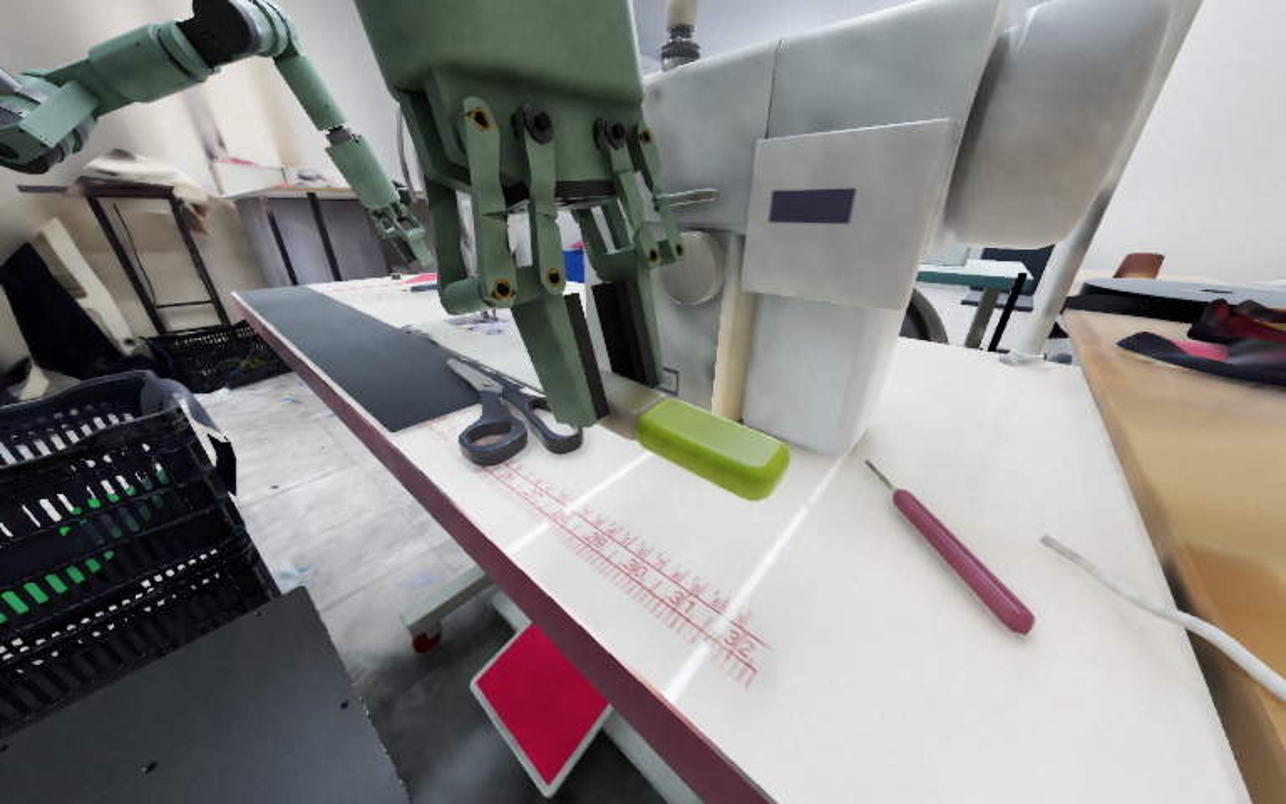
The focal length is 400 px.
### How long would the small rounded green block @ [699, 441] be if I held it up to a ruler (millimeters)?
57

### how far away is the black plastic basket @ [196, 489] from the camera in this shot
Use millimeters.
776

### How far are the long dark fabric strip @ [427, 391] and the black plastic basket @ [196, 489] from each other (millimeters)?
836

